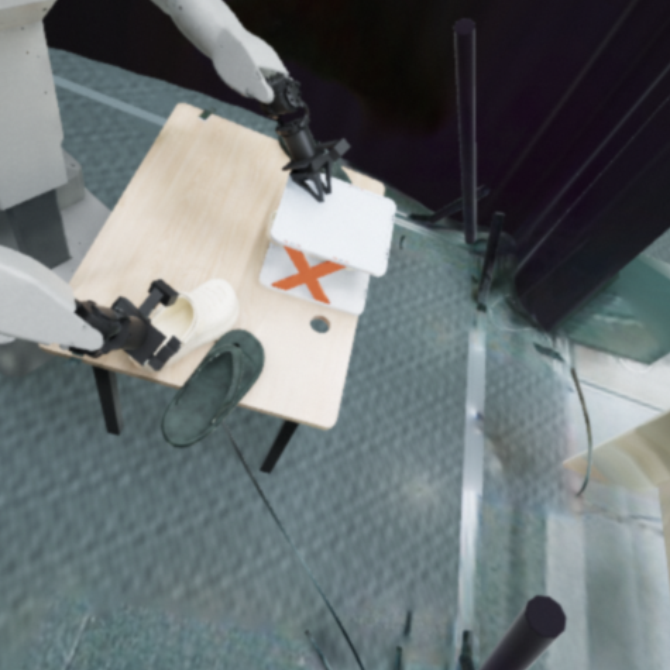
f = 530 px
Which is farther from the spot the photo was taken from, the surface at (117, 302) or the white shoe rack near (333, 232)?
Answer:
the white shoe rack near (333, 232)
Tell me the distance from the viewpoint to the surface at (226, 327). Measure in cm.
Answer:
115.1 centimetres
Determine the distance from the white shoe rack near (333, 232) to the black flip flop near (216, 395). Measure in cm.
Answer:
43.1 centimetres
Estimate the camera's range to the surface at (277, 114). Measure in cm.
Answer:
109.9 centimetres
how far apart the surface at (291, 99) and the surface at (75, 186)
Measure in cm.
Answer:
85.4 centimetres
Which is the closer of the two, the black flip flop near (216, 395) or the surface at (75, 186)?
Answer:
the black flip flop near (216, 395)
